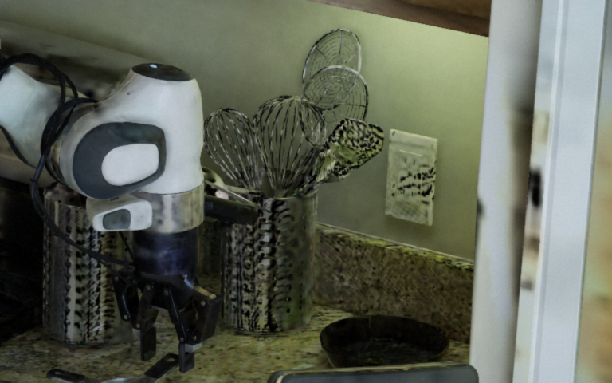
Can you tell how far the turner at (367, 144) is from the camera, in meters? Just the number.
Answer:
3.01
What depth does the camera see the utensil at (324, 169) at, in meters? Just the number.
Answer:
3.02
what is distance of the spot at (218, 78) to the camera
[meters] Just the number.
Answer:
3.23
